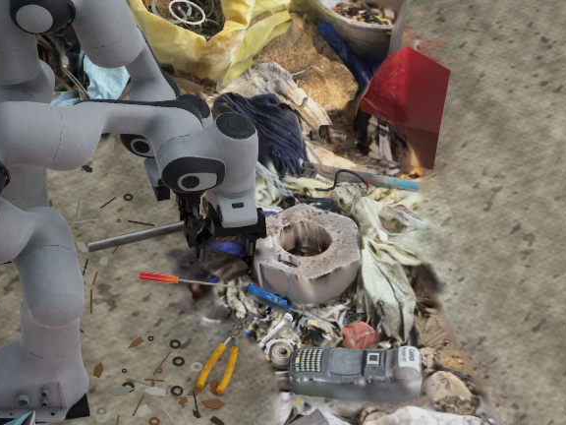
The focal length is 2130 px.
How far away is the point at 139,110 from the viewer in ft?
12.31

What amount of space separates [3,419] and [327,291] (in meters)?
0.71

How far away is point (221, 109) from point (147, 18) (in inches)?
9.94

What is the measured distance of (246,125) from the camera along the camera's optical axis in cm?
372.3

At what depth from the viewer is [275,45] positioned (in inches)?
186.68

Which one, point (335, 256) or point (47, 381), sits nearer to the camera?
point (47, 381)

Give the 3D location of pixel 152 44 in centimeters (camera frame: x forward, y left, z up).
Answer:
(459.7, 28.1, 36.2)

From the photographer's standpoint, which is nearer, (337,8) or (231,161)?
(231,161)

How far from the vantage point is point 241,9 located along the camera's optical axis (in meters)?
4.58

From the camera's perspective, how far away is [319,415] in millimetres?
4035

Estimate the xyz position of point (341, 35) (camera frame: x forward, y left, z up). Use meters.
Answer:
(4.645, -0.128, 0.385)

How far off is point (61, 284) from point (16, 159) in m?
0.29

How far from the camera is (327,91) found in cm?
469.1

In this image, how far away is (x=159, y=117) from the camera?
148.38 inches

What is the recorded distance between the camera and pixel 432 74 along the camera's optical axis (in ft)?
15.19

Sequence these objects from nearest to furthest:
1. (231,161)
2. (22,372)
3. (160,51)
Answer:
(231,161) → (22,372) → (160,51)

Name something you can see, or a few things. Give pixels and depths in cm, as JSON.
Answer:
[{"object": "orange handled pliers", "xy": [235, 329], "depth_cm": 421.4}, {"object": "golden brown mound", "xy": [303, 63], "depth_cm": 472.1}, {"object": "dark grey handheld terminal", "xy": [336, 365], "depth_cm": 408.9}, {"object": "chunky block", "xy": [274, 263], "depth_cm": 427.8}, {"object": "red container", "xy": [384, 122], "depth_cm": 453.9}, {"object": "red handled screwdriver", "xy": [158, 276], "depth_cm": 430.4}]

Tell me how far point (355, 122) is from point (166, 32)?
1.481 feet
